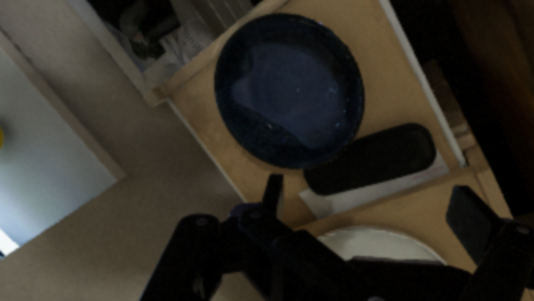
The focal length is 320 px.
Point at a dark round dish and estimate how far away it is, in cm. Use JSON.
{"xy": [286, 87], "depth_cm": 42.3}
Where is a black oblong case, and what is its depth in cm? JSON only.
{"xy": [394, 151], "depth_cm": 40.0}
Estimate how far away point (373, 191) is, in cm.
47.8
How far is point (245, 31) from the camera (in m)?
0.353
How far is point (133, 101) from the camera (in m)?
0.590
